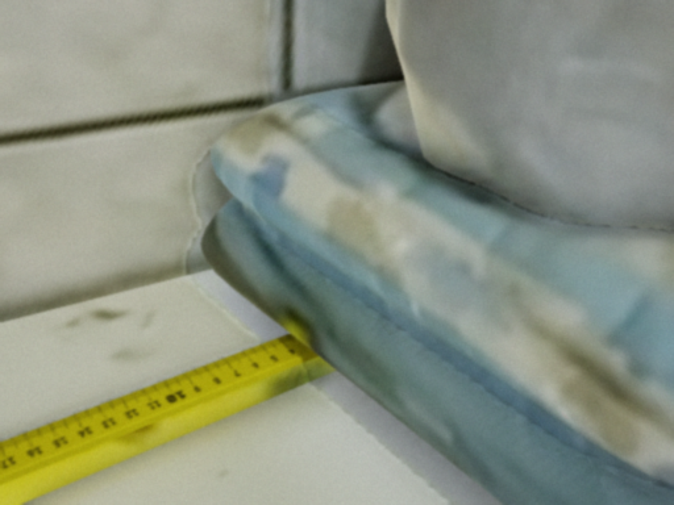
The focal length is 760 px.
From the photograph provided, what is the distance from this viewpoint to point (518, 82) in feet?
0.807

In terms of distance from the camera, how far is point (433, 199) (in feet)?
0.954

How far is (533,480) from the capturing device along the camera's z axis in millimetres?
254

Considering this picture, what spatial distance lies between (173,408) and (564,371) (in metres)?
0.168

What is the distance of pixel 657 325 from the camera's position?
230mm

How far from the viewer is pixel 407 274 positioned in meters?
0.279

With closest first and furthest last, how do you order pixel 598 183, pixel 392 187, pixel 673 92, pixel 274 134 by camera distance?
pixel 673 92 → pixel 598 183 → pixel 392 187 → pixel 274 134

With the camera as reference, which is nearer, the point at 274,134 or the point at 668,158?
the point at 668,158

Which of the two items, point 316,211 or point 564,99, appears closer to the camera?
point 564,99

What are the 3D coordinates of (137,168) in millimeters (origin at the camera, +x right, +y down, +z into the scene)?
(-104, -44, 397)

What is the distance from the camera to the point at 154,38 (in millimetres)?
369

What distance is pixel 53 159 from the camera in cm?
37.0

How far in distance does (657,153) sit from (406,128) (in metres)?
0.125

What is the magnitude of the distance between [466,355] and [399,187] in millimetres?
71

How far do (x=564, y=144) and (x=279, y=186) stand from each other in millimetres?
128

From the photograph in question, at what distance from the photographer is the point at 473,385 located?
27.6 cm

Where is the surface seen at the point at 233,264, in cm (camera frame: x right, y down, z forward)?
(-5.0, 0.6, 36.7)
